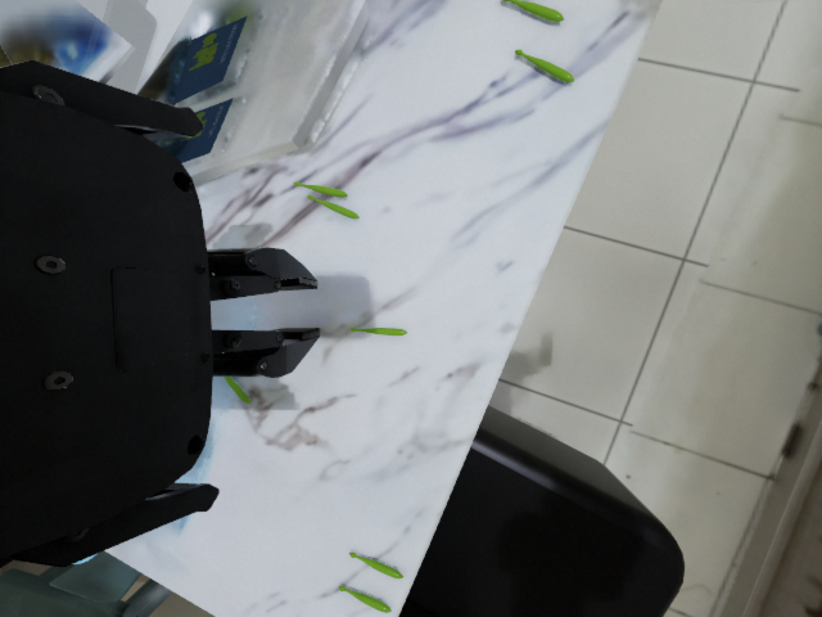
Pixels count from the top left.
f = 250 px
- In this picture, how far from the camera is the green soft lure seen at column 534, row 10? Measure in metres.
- about 0.170 m
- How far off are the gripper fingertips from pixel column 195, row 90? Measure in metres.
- about 0.188 m
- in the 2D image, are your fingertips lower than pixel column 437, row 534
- no
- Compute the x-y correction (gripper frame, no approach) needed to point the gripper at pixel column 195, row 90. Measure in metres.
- 0.091 m to the left, 0.164 m up
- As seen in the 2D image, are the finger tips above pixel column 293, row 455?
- yes
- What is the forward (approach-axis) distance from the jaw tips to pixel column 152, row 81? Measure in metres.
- about 0.013 m
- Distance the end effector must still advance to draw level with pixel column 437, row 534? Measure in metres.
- about 0.210 m
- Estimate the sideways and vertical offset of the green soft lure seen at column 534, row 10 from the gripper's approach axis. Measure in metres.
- 0.157 m to the right, 0.205 m up
